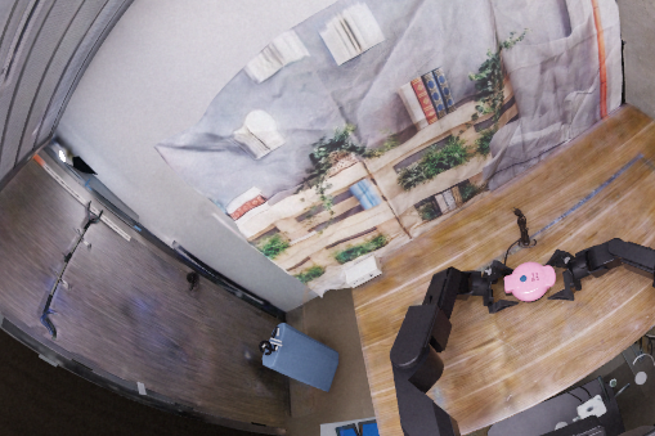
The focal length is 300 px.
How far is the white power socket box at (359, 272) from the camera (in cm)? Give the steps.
Actual size ≈ 14.8 cm
Opposite edges: (346, 280), (379, 263)
Apparent size = √((379 - 346)² + (280 - 263)²) = 37 px
Depth = focal length · actual size / apparent size = 300 · 14.8 / 37 = 120.0 cm
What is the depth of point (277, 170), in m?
0.848
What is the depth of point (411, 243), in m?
1.152
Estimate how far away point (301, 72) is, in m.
0.658
